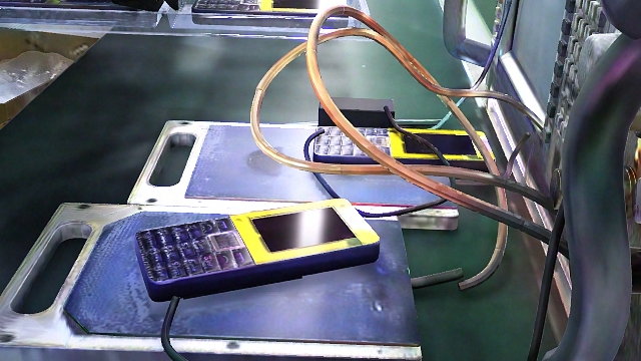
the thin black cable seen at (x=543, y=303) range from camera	31.0 centimeters.
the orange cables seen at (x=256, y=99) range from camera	40.9 centimeters.
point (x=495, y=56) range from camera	67.3 centimeters.
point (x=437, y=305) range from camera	42.1 centimeters.
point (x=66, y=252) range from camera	45.5 centimeters.
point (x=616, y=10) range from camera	23.0 centimeters.
